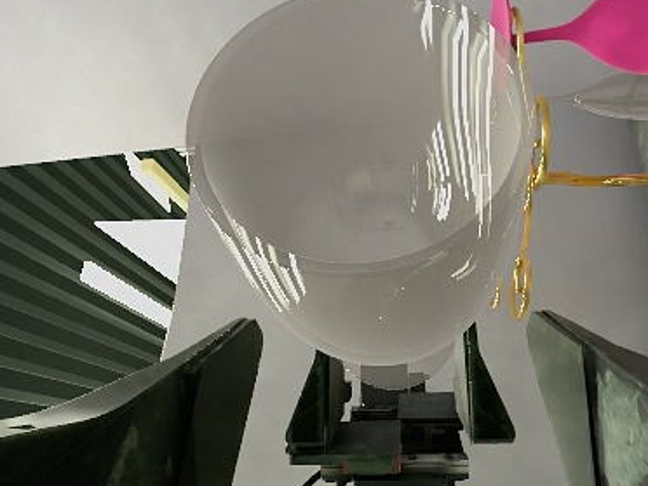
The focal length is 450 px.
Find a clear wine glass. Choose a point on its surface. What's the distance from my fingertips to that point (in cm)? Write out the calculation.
Where the fingertips would meet: pixel (391, 304), depth: about 14.2 cm
Clear wine glass: pixel (398, 155), depth: about 14.7 cm
Forward = object depth - fingertip depth = 14.7 - 14.2 = 0.5 cm
Right of the fingertips: about 0.2 cm
Down from the fingertips: about -4.8 cm
Straight-line distance = sqrt(forward^2 + right^2 + down^2) = sqrt(0.5^2 + 0.2^2 + (-4.8)^2) = 4.8 cm
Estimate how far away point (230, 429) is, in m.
0.13
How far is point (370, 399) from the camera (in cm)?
35.8
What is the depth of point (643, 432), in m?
0.08
